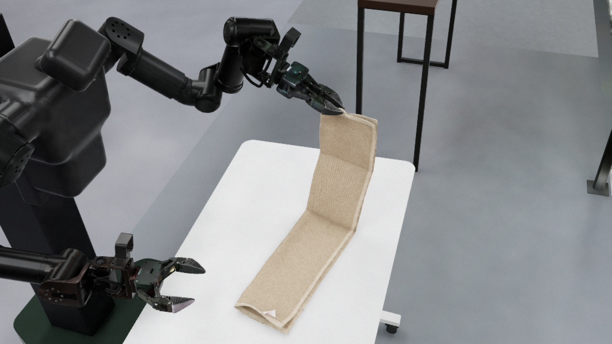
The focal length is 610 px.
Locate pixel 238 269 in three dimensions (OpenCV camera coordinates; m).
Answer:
(-0.186, 0.266, 1.678)

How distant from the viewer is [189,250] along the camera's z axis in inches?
68.51

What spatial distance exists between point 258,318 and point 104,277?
0.389m

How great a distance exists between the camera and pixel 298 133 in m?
3.496

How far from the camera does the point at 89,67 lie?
133.7 cm

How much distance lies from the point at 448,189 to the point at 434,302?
72.8 cm

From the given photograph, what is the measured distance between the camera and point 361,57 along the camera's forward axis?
9.438 ft

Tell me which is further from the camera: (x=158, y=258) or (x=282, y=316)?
(x=158, y=258)

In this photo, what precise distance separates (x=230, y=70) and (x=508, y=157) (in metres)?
2.070

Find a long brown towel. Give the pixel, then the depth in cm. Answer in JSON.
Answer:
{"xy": [347, 191], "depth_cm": 172.8}

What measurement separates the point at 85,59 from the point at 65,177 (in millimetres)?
359

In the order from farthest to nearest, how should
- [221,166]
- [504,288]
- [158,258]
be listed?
[221,166]
[158,258]
[504,288]

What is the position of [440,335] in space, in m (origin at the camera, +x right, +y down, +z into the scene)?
(0.530, 0.648, 2.417)

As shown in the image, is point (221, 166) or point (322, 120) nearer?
point (322, 120)

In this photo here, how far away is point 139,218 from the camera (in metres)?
2.995

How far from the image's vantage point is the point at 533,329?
242.3 cm

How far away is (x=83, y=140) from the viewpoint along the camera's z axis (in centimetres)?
152.4

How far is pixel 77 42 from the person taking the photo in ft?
4.413
